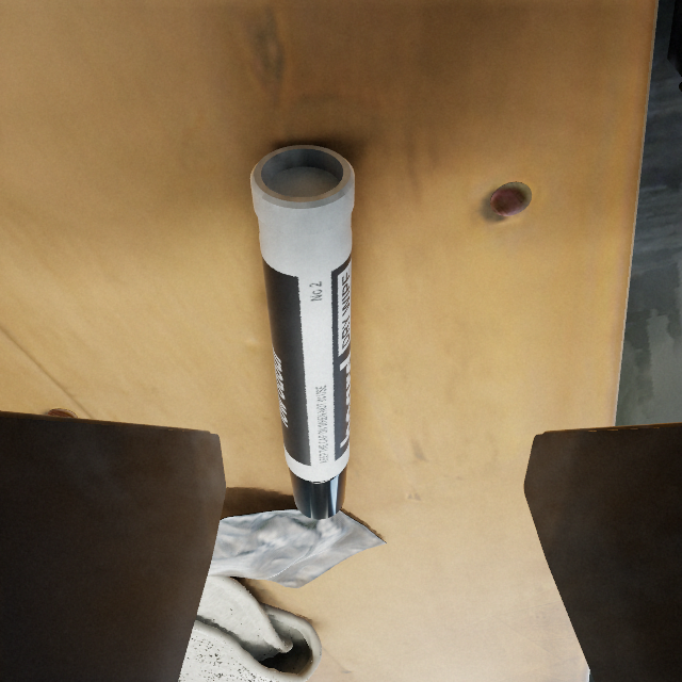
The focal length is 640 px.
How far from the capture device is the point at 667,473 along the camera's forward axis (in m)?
0.058

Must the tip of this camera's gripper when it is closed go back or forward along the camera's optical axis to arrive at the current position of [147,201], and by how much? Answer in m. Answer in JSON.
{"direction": "forward", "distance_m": 0.027}

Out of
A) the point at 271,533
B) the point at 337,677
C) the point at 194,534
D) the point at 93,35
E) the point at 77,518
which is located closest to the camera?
the point at 77,518

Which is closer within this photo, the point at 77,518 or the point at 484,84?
the point at 77,518

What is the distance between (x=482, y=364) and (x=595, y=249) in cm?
4.3

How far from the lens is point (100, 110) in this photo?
0.359 feet

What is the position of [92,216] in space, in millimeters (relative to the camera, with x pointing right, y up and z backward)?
(-49, 25, -126)

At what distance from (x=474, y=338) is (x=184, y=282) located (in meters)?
0.071

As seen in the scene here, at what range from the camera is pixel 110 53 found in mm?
102

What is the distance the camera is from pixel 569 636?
1.148 ft

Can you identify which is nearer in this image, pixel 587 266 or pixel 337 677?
pixel 587 266

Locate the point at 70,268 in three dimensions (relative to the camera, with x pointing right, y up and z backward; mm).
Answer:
(-58, 16, -136)

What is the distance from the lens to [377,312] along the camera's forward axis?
0.492 ft

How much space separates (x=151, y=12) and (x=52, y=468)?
3.19 inches

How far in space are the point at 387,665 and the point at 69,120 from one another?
364 millimetres

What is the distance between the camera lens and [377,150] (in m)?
0.117

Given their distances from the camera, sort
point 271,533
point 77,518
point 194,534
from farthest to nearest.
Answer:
point 271,533 > point 194,534 > point 77,518

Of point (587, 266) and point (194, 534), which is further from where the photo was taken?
point (587, 266)

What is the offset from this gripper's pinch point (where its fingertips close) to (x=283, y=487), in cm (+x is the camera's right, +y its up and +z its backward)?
(-2.4, -3.1, -11.4)

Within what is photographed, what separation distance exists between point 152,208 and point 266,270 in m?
0.027

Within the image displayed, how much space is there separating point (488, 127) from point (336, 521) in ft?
0.505

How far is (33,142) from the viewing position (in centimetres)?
11.4

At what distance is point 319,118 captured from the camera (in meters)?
0.112

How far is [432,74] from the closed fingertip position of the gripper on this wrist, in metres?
0.064

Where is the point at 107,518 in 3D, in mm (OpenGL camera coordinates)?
(-19, -15, -53)

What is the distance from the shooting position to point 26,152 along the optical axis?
11.5 centimetres

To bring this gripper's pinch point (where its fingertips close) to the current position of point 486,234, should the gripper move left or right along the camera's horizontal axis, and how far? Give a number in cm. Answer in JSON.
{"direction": "right", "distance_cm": 2.5}
